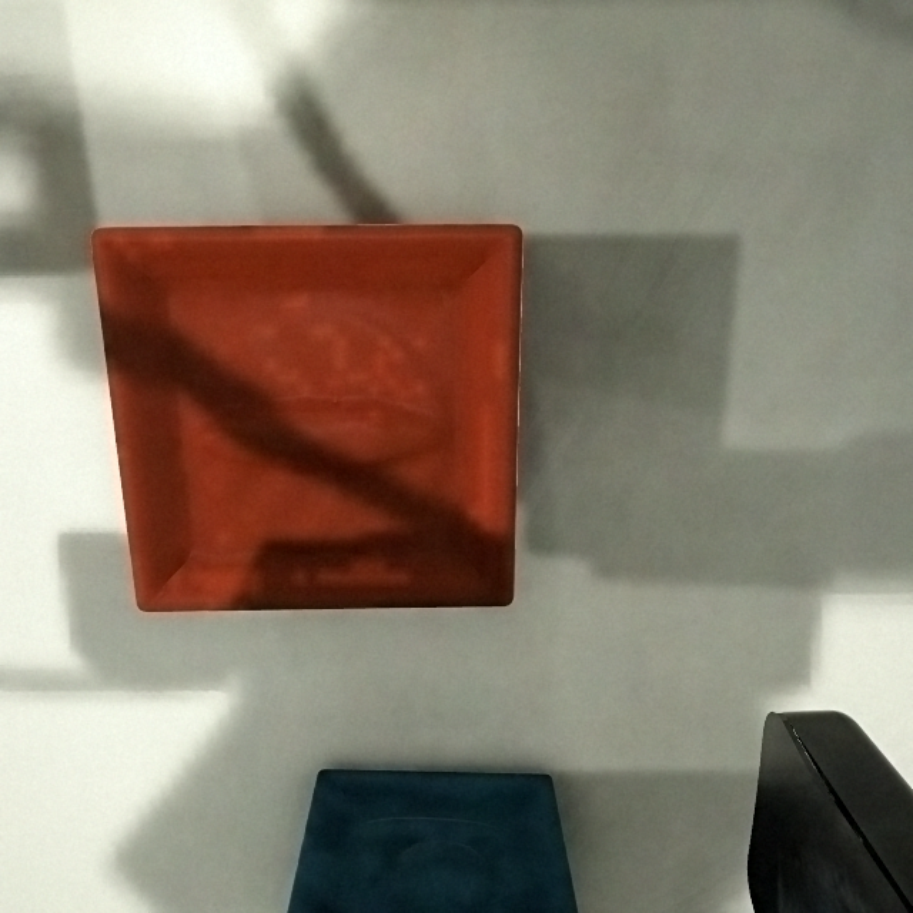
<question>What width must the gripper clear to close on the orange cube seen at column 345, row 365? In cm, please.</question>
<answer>5.3 centimeters</answer>
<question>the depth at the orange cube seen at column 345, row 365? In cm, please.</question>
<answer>10.4 centimeters</answer>
